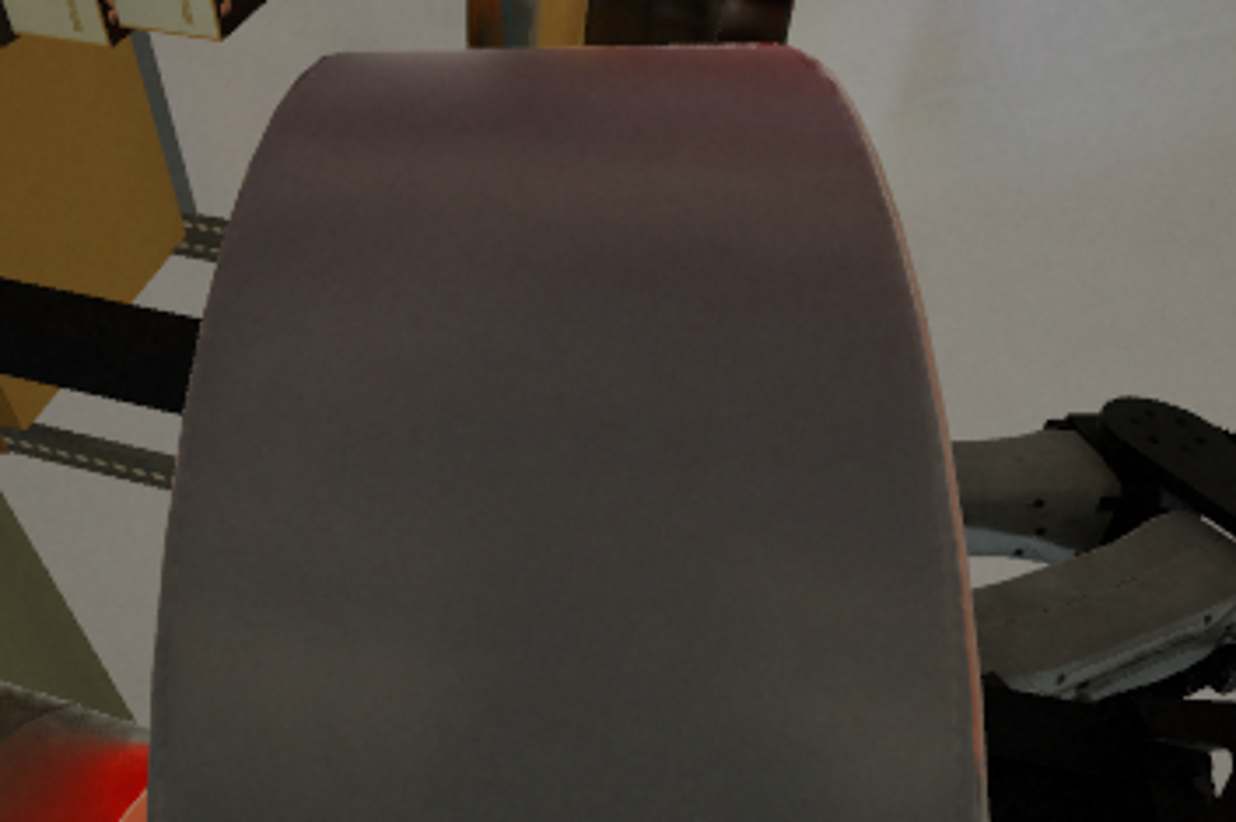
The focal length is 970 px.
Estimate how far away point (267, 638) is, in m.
0.061
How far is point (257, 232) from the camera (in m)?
0.074
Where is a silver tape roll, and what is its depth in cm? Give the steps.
Position in the image: (470, 722)
Opposite edges: (161, 584), (969, 584)
Size in the image = 969 - 161 = 808 px
Actual size ≈ 5.1 cm
Distance from the camera = focal length × actual size / size in the image = 970 × 5.1 / 808 = 6.1 cm
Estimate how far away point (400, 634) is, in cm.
6.1
